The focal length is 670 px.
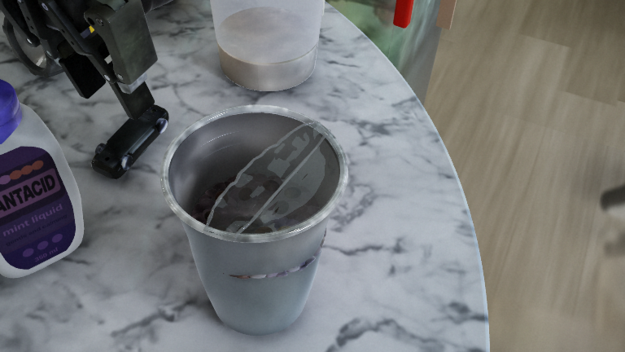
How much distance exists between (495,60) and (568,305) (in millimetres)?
785

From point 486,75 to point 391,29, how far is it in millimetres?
902

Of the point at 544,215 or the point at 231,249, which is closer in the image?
the point at 231,249

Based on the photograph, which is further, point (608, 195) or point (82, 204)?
point (608, 195)

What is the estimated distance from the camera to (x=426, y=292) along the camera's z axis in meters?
0.451

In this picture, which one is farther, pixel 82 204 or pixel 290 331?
pixel 82 204

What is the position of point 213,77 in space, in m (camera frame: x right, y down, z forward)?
(-0.089, -0.089, 0.604)

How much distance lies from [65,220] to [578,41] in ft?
5.932

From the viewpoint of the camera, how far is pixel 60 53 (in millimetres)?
477

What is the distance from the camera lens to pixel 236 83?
592 mm

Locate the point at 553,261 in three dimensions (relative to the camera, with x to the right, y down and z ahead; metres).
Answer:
(0.497, 0.175, 1.385)

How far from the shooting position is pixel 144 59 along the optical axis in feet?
1.400

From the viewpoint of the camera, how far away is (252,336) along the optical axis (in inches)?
16.65

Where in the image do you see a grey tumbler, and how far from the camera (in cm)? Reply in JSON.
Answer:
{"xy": [270, 218], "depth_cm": 33.0}

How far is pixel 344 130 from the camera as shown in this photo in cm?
56.1

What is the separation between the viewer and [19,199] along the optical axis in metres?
0.399

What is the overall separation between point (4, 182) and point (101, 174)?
0.431 feet

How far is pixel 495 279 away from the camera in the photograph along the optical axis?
1348 mm
